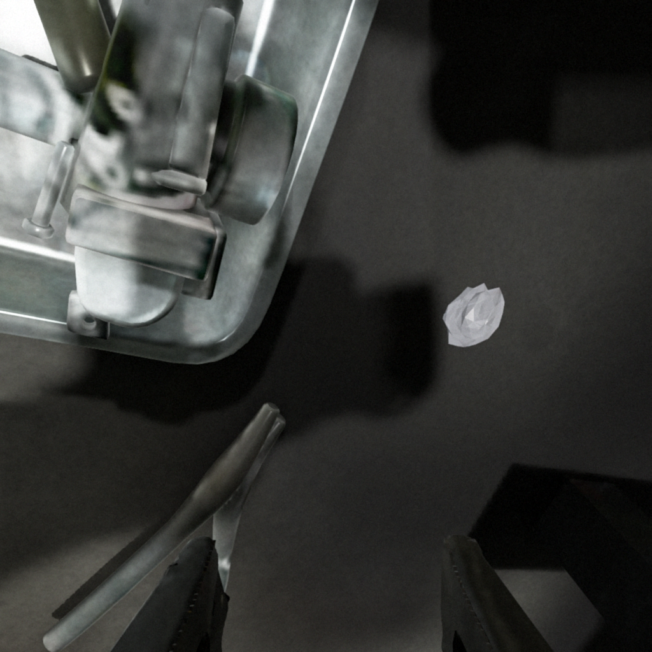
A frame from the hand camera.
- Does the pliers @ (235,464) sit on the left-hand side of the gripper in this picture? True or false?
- true
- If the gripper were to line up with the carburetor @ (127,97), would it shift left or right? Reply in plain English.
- Relative to the gripper, the carburetor @ (127,97) is on the left.
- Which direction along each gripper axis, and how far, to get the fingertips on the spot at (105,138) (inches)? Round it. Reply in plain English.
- In the end effector's own frame, reaching the spot at (105,138) takes a move of 2 in to the left, 2 in up and 3 in forward.
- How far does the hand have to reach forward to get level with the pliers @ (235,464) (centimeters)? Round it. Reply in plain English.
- The approach depth from the fingertips to the pliers @ (235,464) is about 13 cm.
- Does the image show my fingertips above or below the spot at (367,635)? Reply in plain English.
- The fingertips appear above the spot at (367,635) in the image.
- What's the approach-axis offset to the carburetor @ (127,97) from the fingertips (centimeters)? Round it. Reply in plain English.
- Depth-wise, along the approach, the carburetor @ (127,97) lies in front of the fingers by 9 cm.
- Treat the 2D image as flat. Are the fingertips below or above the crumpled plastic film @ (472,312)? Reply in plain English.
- The fingertips appear below the crumpled plastic film @ (472,312) in the 2D image.
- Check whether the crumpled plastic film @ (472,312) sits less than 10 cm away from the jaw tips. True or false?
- false
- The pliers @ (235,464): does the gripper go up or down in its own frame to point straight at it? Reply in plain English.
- To aim directly at the pliers @ (235,464), the end effector must shift, in its own frame, down.
